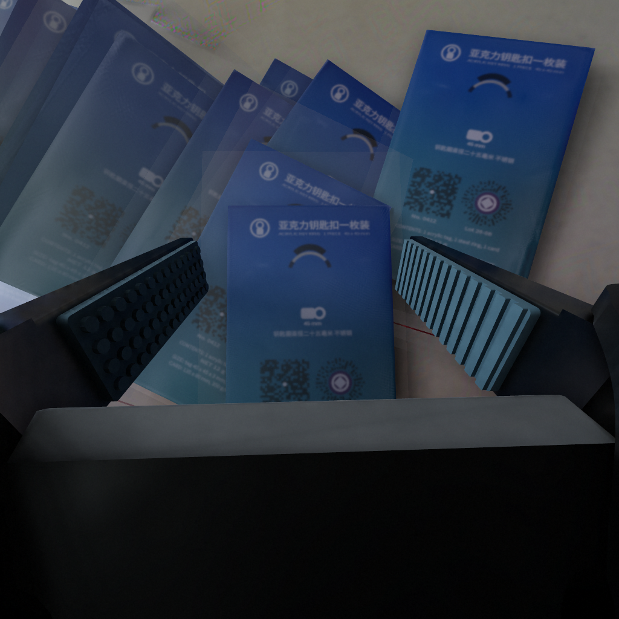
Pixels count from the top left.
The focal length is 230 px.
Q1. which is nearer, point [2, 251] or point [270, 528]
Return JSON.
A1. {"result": "point [270, 528]"}

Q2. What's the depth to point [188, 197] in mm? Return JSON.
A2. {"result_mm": 124}

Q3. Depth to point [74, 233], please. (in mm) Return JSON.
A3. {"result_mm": 118}

